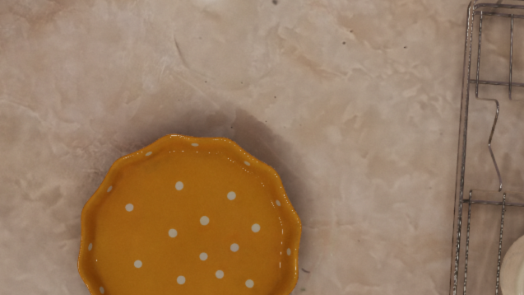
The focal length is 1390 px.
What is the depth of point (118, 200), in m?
1.229
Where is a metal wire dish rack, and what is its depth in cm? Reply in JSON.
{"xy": [468, 35], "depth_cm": 118.1}
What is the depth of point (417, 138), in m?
1.280
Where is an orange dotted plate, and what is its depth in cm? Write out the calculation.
Position in the image: (223, 249)
Edges: (80, 236), (300, 236)
Apparent span = 300 − 80 = 220 px
Physical span ≈ 19.3 cm
Distance from the camera = focal length × physical span / apparent span = 1390 × 19.3 / 220 = 121.9 cm
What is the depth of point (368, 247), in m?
1.271
